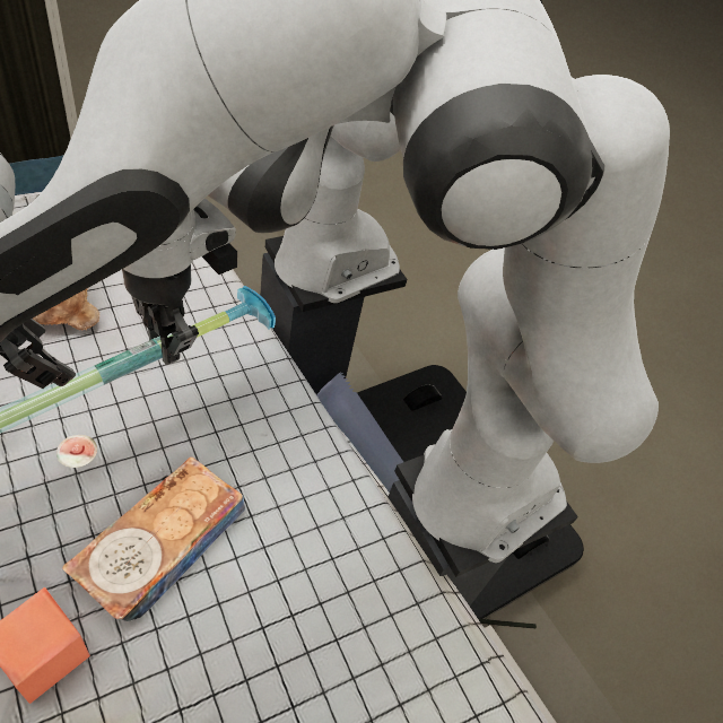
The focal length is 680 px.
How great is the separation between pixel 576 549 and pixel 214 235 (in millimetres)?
1199

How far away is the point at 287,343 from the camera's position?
1234 mm

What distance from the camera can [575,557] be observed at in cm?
155.8

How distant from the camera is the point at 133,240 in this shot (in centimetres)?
41.5

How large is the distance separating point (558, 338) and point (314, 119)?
294 millimetres

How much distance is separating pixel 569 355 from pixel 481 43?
0.961 ft

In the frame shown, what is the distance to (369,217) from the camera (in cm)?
119.2

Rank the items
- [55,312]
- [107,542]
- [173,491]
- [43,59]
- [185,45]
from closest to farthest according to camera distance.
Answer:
[185,45] < [107,542] < [173,491] < [55,312] < [43,59]

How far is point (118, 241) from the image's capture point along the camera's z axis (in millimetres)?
411

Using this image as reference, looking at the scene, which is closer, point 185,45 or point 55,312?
point 185,45

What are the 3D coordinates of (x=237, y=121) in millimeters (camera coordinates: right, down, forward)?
(-70, -135, 384)

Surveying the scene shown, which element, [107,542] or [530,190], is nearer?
[530,190]

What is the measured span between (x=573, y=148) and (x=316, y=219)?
72.8cm

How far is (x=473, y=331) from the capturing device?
0.715 m

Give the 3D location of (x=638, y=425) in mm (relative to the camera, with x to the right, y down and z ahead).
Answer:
(248, 57, 610)

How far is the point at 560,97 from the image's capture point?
0.374 meters

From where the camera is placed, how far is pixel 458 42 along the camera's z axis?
38.2 centimetres
